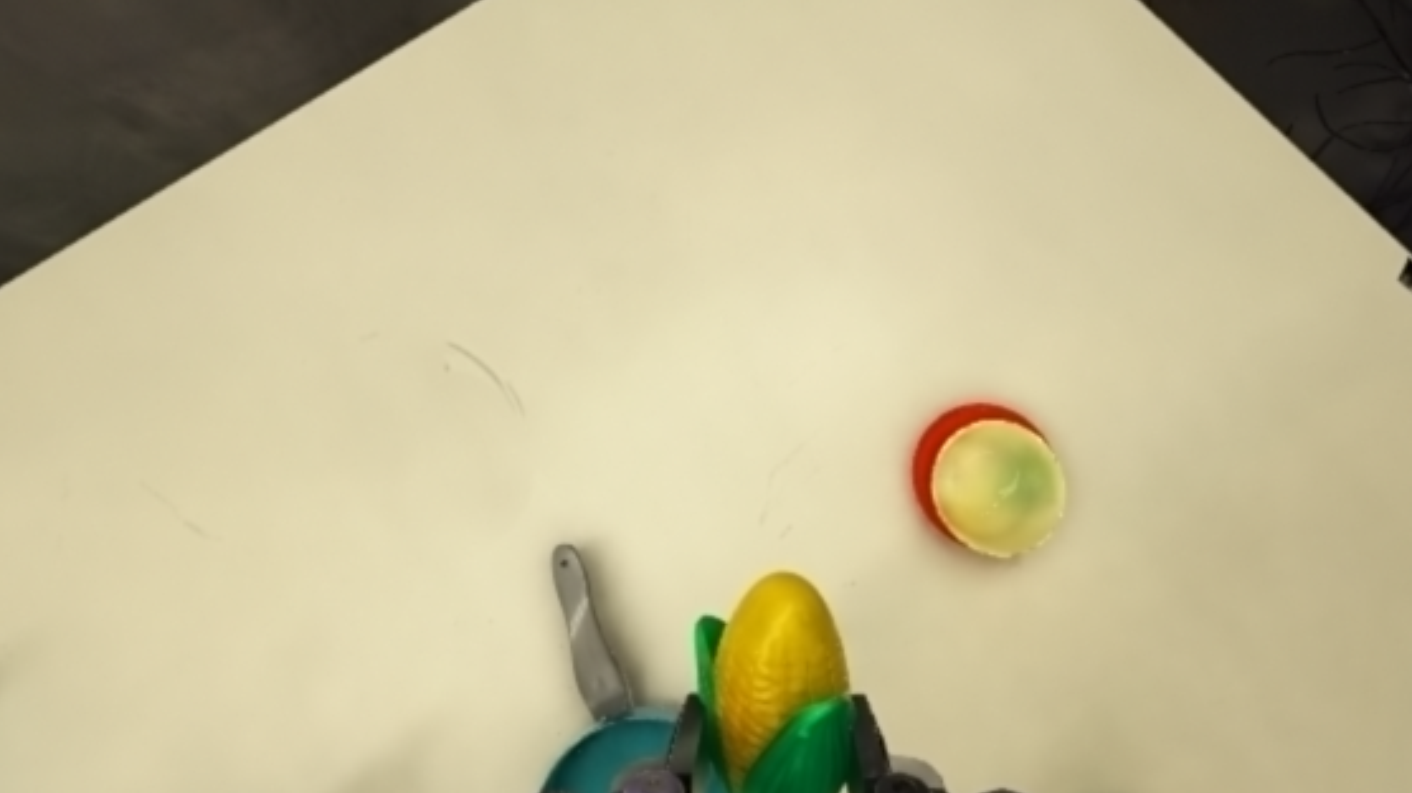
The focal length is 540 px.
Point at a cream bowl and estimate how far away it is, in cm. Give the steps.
Pixel: (974, 495)
Edges: (998, 421), (998, 557)
Size in the image = 557 − 421 = 136 px
True size ≈ 8.4 cm
Distance from the camera = focal length × true size ÷ size in the image = 540 × 8.4 ÷ 136 = 33.4 cm
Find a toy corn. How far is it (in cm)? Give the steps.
Pixel: (766, 659)
Edges: (707, 718), (851, 690)
Size in the image = √((851 − 707)² + (718 − 690)²) = 147 px
True size ≈ 4.0 cm
Distance from the camera = focal length × true size ÷ size in the image = 540 × 4.0 ÷ 147 = 14.7 cm
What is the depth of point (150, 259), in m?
0.379
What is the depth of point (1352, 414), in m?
0.381
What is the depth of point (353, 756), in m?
0.325
